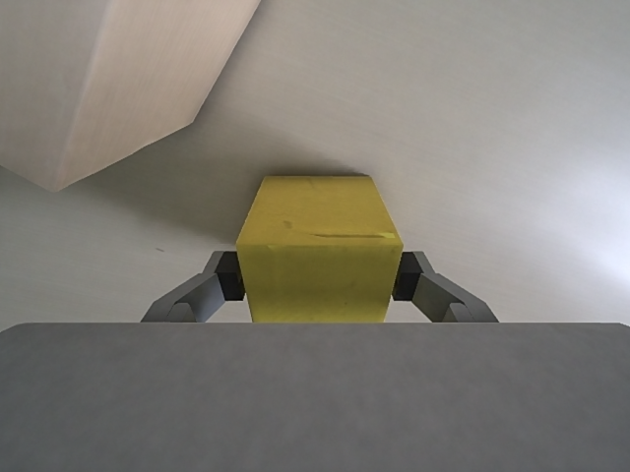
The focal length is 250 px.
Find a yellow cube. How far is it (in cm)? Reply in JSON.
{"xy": [288, 247], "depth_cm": 8.9}
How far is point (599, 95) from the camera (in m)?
0.117
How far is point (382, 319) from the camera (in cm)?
11.1
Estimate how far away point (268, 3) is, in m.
0.099
